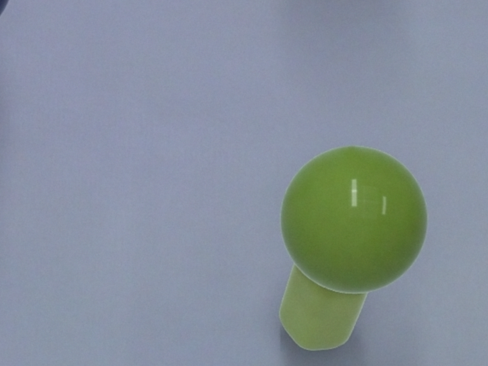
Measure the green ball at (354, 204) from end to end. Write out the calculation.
True size ≈ 3.4 cm
Opposite edges: (354, 145), (354, 293)
Apparent size = 293 - 145 = 148 px
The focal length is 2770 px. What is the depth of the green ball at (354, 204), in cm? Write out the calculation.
Depth = focal length × true size / apparent size = 2770 × 3.4 / 148 = 63.6 cm
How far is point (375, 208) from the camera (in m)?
0.635
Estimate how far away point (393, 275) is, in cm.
64.4
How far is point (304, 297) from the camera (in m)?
0.681
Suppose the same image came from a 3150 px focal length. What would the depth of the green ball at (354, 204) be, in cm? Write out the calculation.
Depth = focal length × true size / apparent size = 3150 × 3.4 / 148 = 72.4 cm
